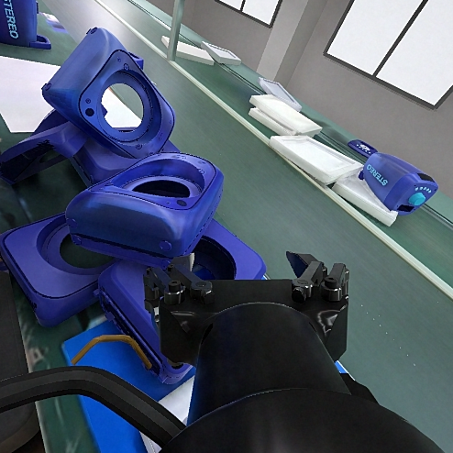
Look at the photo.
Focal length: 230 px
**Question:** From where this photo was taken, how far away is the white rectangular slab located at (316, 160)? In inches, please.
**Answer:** Along the camera's viewing axis, the white rectangular slab located at (316, 160) is 39.9 in out.

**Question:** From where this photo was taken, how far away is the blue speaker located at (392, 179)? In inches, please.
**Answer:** Along the camera's viewing axis, the blue speaker located at (392, 179) is 36.1 in out.

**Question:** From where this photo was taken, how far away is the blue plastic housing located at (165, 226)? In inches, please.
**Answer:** Along the camera's viewing axis, the blue plastic housing located at (165, 226) is 10.9 in out.

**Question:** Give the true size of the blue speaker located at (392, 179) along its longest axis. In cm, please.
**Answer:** In the real world, the longest dimension of the blue speaker located at (392, 179) is about 27.6 cm.

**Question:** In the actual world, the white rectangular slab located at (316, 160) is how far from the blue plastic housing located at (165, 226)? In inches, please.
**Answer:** The white rectangular slab located at (316, 160) and the blue plastic housing located at (165, 226) are 35.0 in apart.

